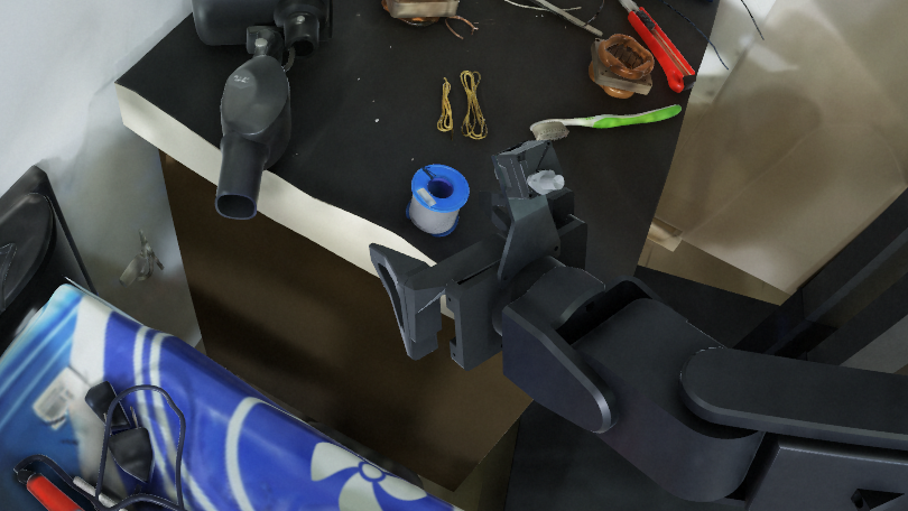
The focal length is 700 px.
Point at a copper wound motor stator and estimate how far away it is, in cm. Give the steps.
Position in the image: (624, 57)
Edge pixels: (589, 64), (653, 68)
Size in pixels = √((653 - 589)² + (68 - 64)²) = 64 px
Actual size ≈ 7.3 cm
Distance = focal length × actual size / size in pixels = 700 × 7.3 / 64 = 79.8 cm
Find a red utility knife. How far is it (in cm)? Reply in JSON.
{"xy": [678, 65], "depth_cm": 83.3}
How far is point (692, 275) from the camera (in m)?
1.588
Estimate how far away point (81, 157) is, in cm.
64.6
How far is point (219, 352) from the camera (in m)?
1.137
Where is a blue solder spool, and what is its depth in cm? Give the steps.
Position in the image: (434, 215)
Edge pixels: (422, 230), (449, 167)
Size in pixels = √((449 - 422)² + (230 - 167)²) = 69 px
Actual size ≈ 5.9 cm
Distance = focal length × actual size / size in pixels = 700 × 5.9 / 69 = 59.9 cm
